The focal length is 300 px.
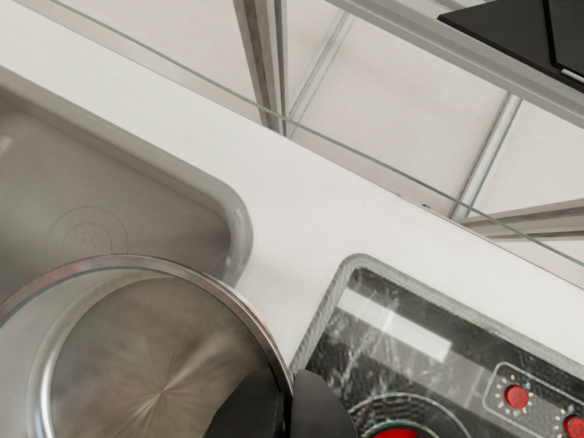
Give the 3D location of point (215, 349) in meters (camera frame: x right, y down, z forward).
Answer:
(-0.027, 0.046, 0.107)

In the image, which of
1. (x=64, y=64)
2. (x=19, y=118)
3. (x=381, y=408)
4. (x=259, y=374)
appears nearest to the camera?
(x=259, y=374)

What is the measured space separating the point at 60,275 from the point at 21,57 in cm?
19.6

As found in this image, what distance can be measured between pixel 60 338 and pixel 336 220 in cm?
14.0

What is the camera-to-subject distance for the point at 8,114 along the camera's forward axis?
0.763 feet

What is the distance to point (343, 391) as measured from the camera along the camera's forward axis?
0.17 m

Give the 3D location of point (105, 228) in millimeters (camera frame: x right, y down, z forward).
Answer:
(-146, 8, 237)

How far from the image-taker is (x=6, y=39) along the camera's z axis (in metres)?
0.20

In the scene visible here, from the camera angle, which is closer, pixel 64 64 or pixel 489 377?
pixel 489 377

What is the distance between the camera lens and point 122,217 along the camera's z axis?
0.24 m

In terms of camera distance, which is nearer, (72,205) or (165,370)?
(165,370)

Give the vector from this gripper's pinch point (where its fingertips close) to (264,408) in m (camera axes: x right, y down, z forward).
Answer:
(-0.005, -0.017, -0.028)

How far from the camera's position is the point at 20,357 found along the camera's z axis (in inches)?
3.82

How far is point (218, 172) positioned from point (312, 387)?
139 millimetres

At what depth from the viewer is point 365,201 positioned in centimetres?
18.6

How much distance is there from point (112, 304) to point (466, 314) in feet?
0.59

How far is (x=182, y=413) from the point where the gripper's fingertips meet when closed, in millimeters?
38

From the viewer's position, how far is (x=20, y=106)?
0.727 feet

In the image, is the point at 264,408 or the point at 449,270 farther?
the point at 449,270

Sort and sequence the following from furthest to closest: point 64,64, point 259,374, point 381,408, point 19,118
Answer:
point 19,118, point 64,64, point 381,408, point 259,374

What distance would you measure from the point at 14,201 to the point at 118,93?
13.6cm

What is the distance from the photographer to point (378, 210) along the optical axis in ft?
0.61

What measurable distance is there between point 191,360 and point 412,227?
141mm

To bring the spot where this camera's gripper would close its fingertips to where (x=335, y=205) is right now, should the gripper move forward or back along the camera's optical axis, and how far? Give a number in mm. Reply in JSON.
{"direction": "forward", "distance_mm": 89}

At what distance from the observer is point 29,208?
238 mm

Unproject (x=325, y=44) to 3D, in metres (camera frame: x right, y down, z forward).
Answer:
(0.080, -0.414, 0.716)

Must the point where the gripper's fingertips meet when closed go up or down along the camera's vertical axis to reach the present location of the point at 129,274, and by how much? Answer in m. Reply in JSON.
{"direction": "up", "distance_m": 0.040}
